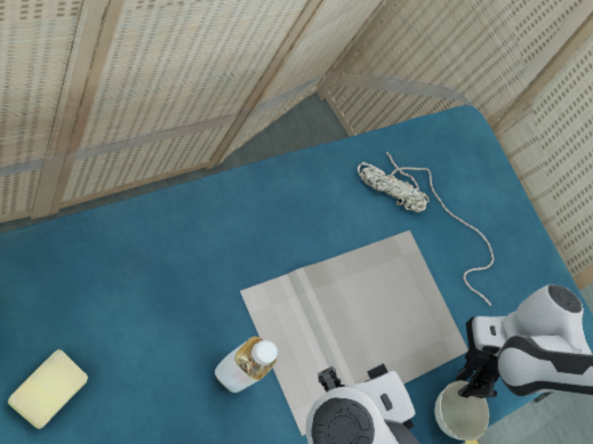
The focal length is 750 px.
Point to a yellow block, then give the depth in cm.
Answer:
(37, 390), 124.9 cm

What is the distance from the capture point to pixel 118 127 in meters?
1.83

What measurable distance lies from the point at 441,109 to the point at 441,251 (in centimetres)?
64.3

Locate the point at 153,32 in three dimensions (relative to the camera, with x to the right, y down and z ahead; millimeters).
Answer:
(-281, -376, 1500)

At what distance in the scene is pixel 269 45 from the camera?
69.32 inches

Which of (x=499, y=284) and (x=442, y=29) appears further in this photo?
(x=442, y=29)

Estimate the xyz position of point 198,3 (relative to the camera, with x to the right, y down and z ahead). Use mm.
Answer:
(-190, -425, 1467)

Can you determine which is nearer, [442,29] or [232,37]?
[232,37]

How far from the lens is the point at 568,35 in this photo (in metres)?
1.71

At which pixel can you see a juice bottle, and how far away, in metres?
[232, 374], 1.332 metres

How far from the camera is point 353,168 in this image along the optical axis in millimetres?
1701

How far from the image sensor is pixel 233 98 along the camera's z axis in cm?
196.6

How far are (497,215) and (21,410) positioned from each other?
3.749ft

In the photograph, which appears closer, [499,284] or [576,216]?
[499,284]

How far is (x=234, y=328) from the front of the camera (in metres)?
1.45

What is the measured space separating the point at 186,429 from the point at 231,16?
32.47 inches

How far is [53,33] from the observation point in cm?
137.4

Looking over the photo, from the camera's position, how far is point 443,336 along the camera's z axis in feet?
5.32

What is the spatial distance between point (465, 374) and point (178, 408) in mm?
586
